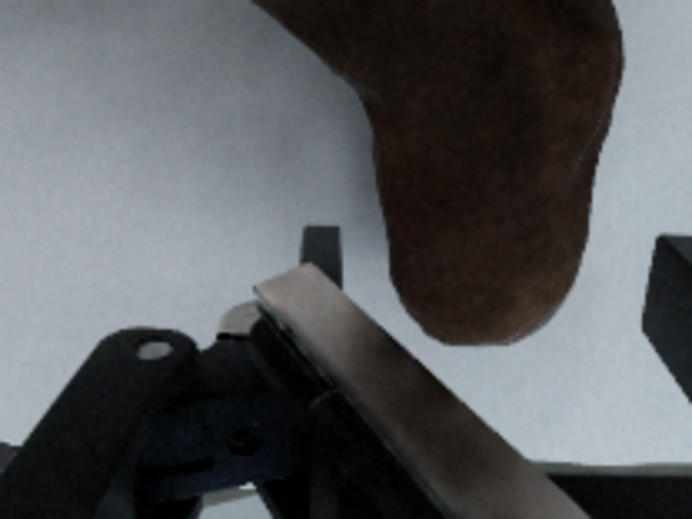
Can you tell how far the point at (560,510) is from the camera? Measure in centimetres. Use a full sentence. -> The distance from the camera to the point at (560,510) is 7.8 centimetres.
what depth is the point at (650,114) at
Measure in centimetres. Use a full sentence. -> The depth of the point at (650,114) is 20.2 centimetres.
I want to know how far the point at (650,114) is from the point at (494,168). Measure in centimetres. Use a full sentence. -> The point at (494,168) lies at a distance from the point at (650,114) of about 8.3 centimetres.
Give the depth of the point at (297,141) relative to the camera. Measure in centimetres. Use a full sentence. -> The point at (297,141) sits 16.8 centimetres from the camera.
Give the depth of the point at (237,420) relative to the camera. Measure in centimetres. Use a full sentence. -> The z-distance from the camera to the point at (237,420) is 11.7 centimetres.
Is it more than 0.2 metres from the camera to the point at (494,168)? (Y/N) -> N
